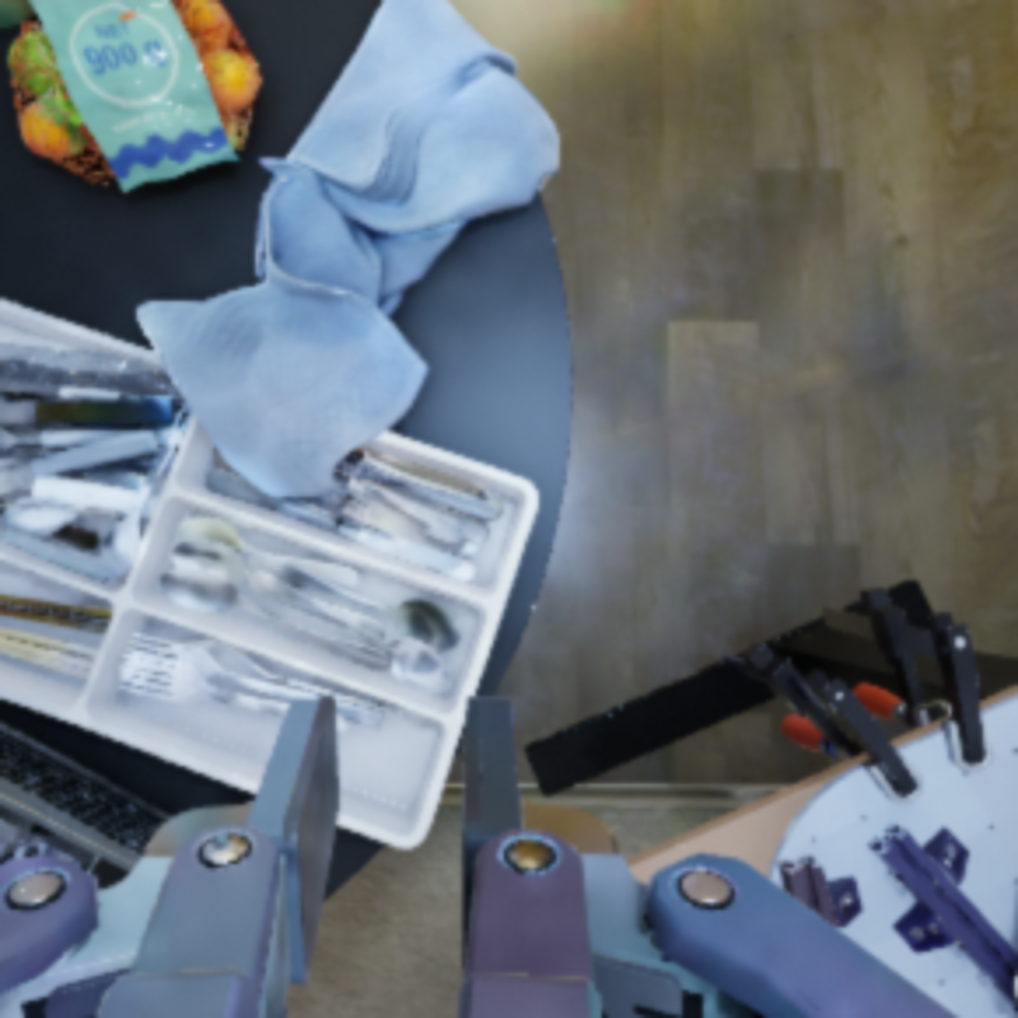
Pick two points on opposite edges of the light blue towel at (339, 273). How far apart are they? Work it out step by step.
Real size ~ 41.6 cm
Edges: (210, 439), (510, 56)
Size in the image = sqrt((510 - 210)**2 + (439 - 56)**2) = 487 px
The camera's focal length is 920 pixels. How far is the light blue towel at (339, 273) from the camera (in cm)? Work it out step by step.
Distance = focal length * real size / size in the image = 920 * 41.6 / 487 = 78.6 cm
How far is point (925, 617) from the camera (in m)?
1.43
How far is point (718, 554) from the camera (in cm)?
146.7
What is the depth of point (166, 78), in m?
0.74
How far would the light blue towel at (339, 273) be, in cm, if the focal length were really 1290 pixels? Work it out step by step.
Distance = focal length * real size / size in the image = 1290 * 41.6 / 487 = 110.2 cm
